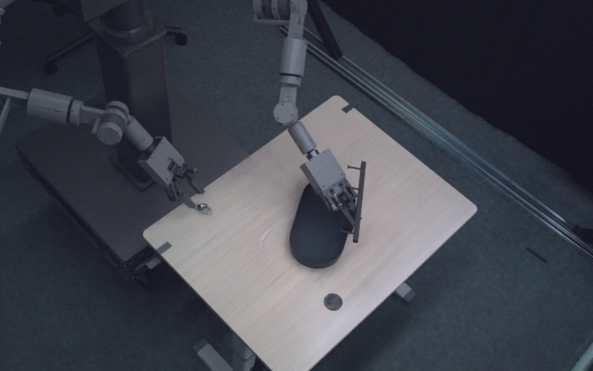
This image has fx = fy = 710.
[request] In terms of depth, which comes first from the camera: the spot at pixel [93, 307] or the spot at pixel [280, 236]? Use a full sentence.
[reply] Of the spot at pixel [93, 307] and the spot at pixel [280, 236], nearest the camera position is the spot at pixel [280, 236].
[request] In terms of depth, which comes first from the camera: the spot at pixel [261, 336] or the spot at pixel [352, 35]? Use a full sentence.
[reply] Of the spot at pixel [261, 336] and the spot at pixel [352, 35], nearest the camera position is the spot at pixel [261, 336].
[request] In terms of depth, which comes first from the camera: the spot at pixel [265, 226] or the spot at pixel [9, 116]? Use a full sentence.
[reply] Of the spot at pixel [265, 226] and the spot at pixel [9, 116], nearest the camera position is the spot at pixel [265, 226].
[request] Looking at this photo, what's the depth of the spot at pixel [194, 164], in feet? Use a full sentence.
[reply] In camera coordinates, the spot at pixel [194, 164] has a depth of 7.9 feet.
[request] How far would I have to move to get from the spot at pixel [280, 236] to the spot at pixel [194, 164] in a straight line, in feet? Use a full sentence.
[reply] Between the spot at pixel [280, 236] and the spot at pixel [194, 164], the distance is 1.7 feet.
